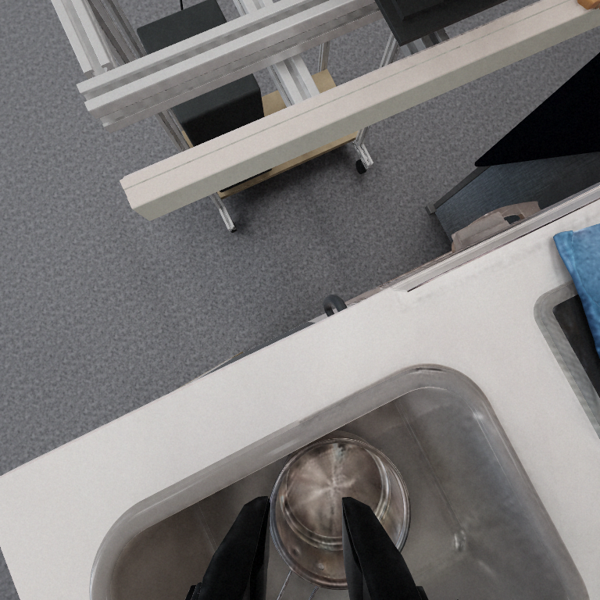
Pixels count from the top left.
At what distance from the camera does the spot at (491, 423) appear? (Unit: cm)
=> 14.8 centimeters
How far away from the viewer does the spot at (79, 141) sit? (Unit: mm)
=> 826 millimeters
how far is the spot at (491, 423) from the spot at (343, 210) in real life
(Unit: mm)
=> 762 millimeters
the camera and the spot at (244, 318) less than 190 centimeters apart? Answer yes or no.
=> yes
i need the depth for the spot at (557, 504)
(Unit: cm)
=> 15.1 centimeters
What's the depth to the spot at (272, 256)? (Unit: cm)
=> 80.9 centimeters
